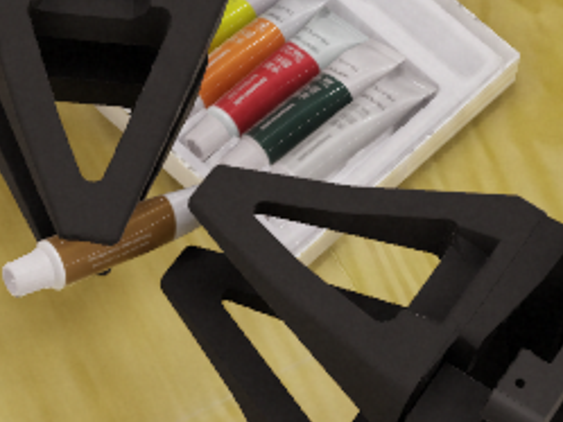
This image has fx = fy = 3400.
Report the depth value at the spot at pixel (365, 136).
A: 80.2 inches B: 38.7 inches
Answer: B
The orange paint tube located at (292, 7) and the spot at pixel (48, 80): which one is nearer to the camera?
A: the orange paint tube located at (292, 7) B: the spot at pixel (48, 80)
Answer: B
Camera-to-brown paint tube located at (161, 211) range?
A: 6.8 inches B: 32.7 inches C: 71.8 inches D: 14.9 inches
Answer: B
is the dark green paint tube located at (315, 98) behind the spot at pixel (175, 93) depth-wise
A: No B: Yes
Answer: B
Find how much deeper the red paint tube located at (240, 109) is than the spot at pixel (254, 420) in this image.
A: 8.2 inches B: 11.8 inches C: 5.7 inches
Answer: C
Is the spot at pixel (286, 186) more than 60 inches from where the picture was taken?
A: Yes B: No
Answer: B
